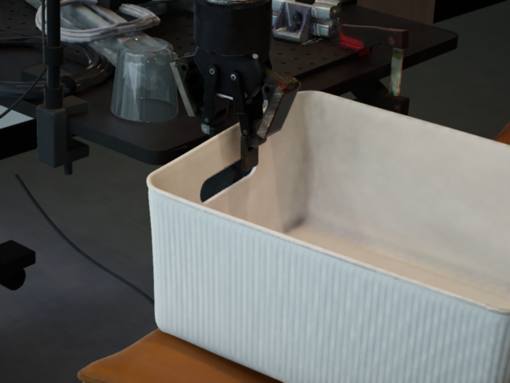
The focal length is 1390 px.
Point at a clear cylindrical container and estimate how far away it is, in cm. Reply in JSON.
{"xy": [137, 87], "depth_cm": 152.2}
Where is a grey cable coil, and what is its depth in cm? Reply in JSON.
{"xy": [153, 20], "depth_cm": 167.6}
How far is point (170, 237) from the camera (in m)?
1.25
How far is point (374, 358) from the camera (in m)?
1.17
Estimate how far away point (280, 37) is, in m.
1.79
